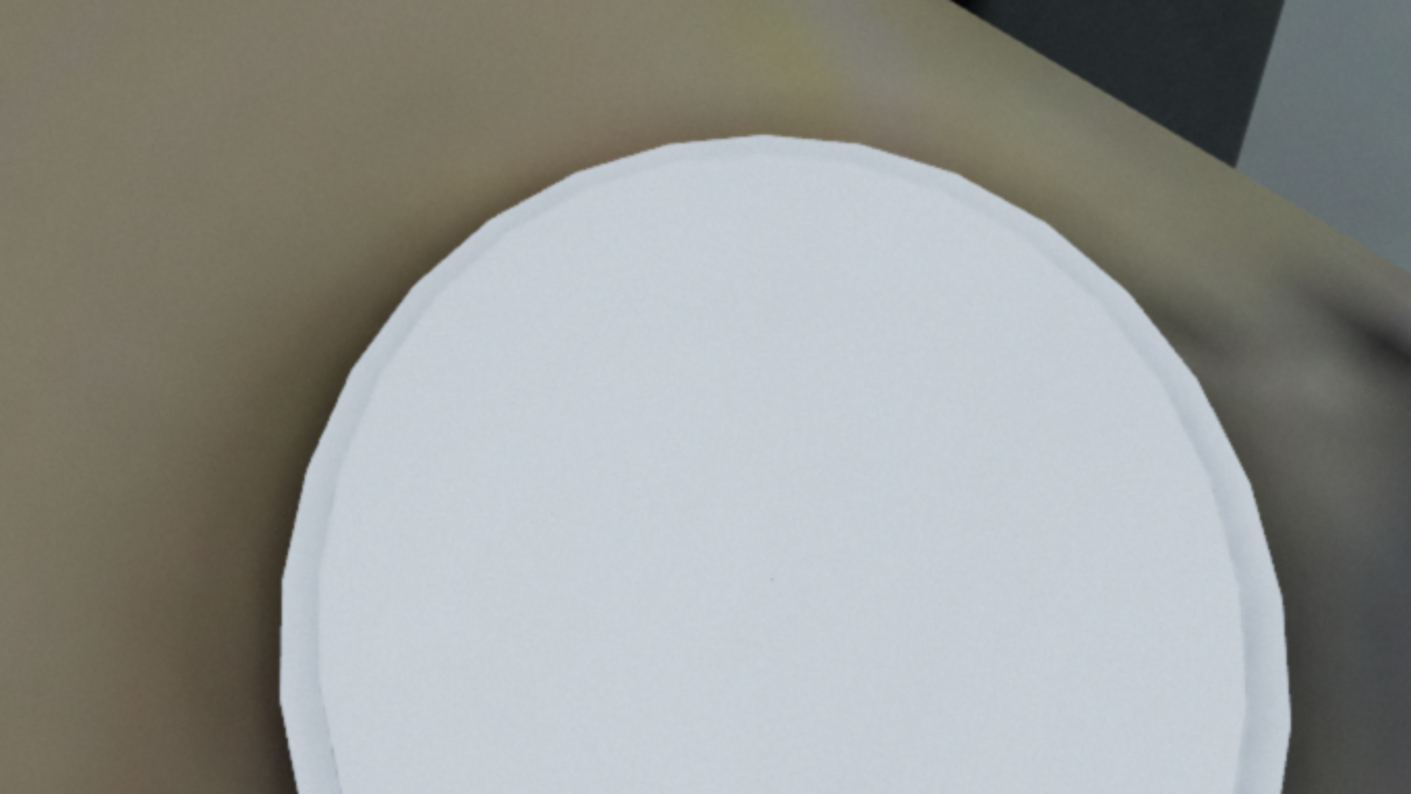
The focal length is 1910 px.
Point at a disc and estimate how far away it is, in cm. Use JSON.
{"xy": [773, 699], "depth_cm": 14.0}
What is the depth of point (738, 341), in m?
0.16
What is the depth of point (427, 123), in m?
0.18
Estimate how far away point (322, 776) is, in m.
0.14
